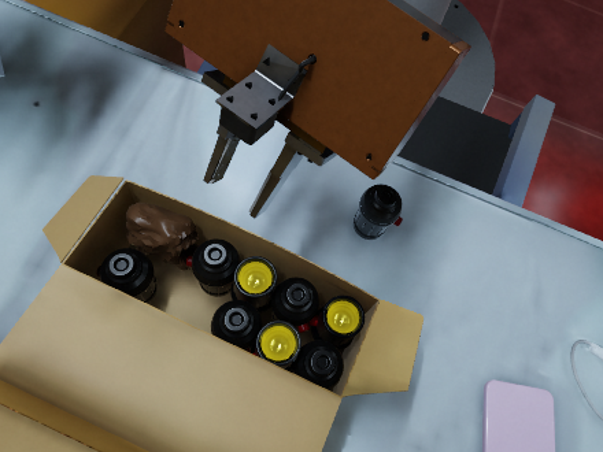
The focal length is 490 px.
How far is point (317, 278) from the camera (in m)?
0.40
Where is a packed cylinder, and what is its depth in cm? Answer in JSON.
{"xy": [261, 284], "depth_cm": 39.9}
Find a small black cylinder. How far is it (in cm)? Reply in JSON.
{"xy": [380, 214], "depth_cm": 43.8}
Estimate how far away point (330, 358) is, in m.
0.37
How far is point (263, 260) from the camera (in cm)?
39.0
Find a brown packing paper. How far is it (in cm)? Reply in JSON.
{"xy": [170, 237], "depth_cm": 37.6}
